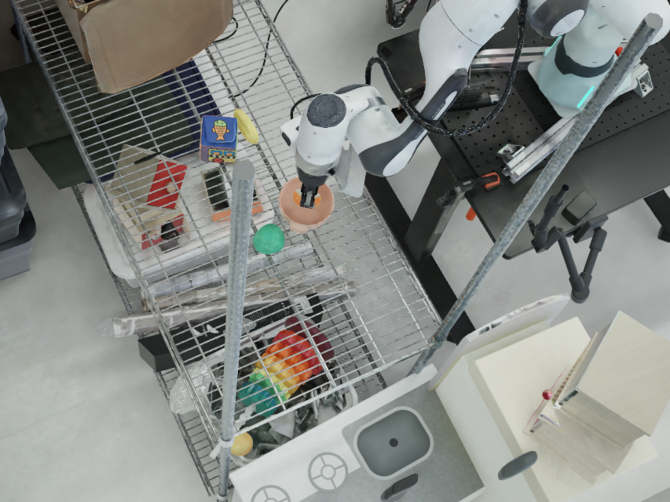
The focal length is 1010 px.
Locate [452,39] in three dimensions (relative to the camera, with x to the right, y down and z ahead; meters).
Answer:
(0.203, -0.365, 1.744)

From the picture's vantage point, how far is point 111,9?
2.124 meters

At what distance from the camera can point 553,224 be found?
223.4cm

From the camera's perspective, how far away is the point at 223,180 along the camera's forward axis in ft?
8.586

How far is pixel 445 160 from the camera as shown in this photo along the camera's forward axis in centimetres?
226.9

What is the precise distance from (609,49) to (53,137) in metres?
1.373

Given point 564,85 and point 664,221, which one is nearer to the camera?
point 564,85

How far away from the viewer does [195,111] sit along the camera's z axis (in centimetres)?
228.2

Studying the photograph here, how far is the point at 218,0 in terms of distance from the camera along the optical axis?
226.4cm

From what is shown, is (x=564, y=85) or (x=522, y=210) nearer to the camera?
(x=522, y=210)

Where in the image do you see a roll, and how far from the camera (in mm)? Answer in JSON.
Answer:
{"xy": [126, 322], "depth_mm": 2604}

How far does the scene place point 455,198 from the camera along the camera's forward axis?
225.1 cm

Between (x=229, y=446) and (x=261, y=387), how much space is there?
1.436ft

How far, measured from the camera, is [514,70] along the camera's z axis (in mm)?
1796

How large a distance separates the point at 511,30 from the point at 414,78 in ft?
0.942

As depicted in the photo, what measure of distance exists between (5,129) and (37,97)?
122mm

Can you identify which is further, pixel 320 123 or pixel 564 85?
pixel 564 85

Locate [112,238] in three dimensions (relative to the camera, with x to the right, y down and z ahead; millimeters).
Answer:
(-571, -31, 2579)
